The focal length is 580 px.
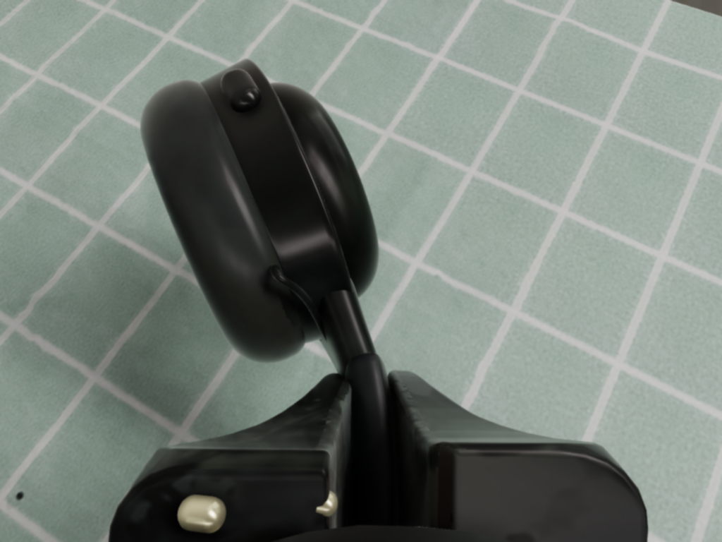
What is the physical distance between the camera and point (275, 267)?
108mm

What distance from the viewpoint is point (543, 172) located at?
23.4 centimetres

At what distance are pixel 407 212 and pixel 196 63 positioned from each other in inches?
4.91

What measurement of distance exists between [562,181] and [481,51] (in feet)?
0.246

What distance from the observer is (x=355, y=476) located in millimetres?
109

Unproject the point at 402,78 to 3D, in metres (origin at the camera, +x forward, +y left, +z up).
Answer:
(0.257, -0.019, 0.086)

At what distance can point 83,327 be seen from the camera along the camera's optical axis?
21.3 cm

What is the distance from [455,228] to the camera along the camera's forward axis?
225 mm

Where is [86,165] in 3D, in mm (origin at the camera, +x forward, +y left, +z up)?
(243, 116, 45)

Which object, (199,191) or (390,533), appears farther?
(199,191)

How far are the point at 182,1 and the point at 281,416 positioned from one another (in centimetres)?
25.5

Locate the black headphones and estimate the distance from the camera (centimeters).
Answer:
[249, 187], 10.9 centimeters

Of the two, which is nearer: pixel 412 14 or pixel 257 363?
pixel 257 363

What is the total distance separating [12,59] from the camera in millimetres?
270

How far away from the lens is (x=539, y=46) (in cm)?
26.2

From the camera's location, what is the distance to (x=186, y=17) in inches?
10.93

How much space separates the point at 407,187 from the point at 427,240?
0.082 ft

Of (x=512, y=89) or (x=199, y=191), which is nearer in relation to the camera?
(x=199, y=191)
